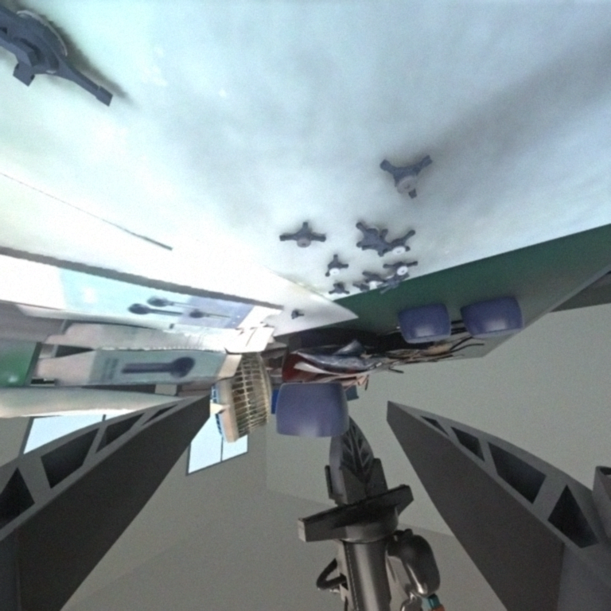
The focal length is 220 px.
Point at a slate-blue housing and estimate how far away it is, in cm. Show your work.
Position in the image: (293, 418)
Opposite edges: (276, 409), (348, 409)
Apparent size = 348 - 276 = 72 px
Actual size ≈ 8.7 cm
Depth = focal length * actual size / apparent size = 220 * 8.7 / 72 = 26.6 cm
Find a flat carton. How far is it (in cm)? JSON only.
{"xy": [30, 286], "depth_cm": 20.1}
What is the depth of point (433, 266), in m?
0.254
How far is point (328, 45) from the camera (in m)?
0.082
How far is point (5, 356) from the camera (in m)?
0.426
